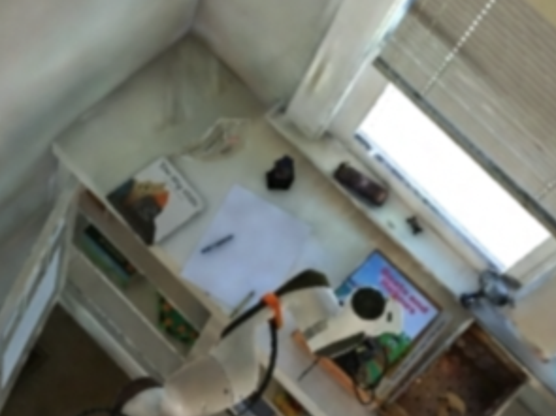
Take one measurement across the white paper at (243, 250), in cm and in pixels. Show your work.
Physical span: about 21.6 cm
Endpoints: (207, 229), (286, 275)
Span in pixels = sqrt((286 - 207)^2 + (275 - 229)^2) = 91 px
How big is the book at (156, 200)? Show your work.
Physical span: about 18.1 cm
Endpoints: (126, 223), (184, 180)
Span in pixels = sqrt((184 - 126)^2 + (223 - 180)^2) = 72 px
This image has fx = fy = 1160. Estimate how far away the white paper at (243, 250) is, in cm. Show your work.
Distance from the camera = focal length * physical span / span in pixels = 1160 * 21.6 / 91 = 275.3 cm
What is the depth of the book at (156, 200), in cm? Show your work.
Distance from the camera = focal length * physical span / span in pixels = 1160 * 18.1 / 72 = 291.6 cm
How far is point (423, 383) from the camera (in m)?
2.680
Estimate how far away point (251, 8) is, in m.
2.650
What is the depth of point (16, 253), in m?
3.279
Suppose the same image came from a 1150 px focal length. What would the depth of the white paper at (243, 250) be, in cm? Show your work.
Distance from the camera = focal length * physical span / span in pixels = 1150 * 21.6 / 91 = 273.0 cm
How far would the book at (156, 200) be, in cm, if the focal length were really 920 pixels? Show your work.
Distance from the camera = focal length * physical span / span in pixels = 920 * 18.1 / 72 = 231.3 cm
